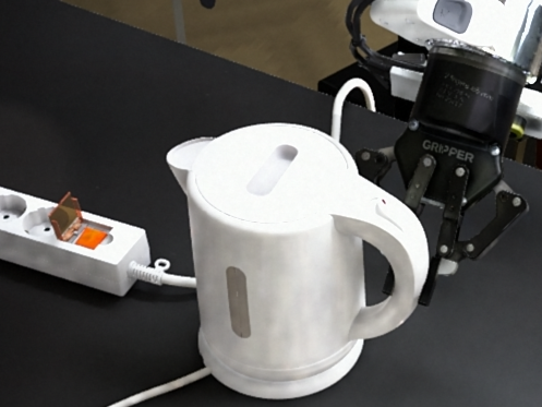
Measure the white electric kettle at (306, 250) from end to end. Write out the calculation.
Real size ≈ 19.1 cm
Edge pixels: (280, 123), (330, 367)
Size in the image = √((330 − 280)² + (367 − 123)²) = 249 px
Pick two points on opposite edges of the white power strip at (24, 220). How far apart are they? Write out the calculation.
Real size ≈ 6.0 cm
Edge pixels: (11, 261), (32, 196)
Size in the image = √((32 − 11)² + (261 − 196)²) = 68 px
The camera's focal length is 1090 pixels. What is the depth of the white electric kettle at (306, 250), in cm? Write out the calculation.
Depth = focal length × real size / size in the image = 1090 × 19.1 / 249 = 83.6 cm
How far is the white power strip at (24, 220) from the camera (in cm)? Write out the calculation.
Depth = focal length × real size / size in the image = 1090 × 6.0 / 68 = 96.2 cm
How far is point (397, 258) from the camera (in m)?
0.778
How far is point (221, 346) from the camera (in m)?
0.842
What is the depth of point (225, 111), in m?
1.125
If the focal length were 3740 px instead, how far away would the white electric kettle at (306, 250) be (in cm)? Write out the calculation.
Depth = focal length × real size / size in the image = 3740 × 19.1 / 249 = 286.9 cm
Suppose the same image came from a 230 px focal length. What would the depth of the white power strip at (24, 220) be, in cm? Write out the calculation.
Depth = focal length × real size / size in the image = 230 × 6.0 / 68 = 20.3 cm
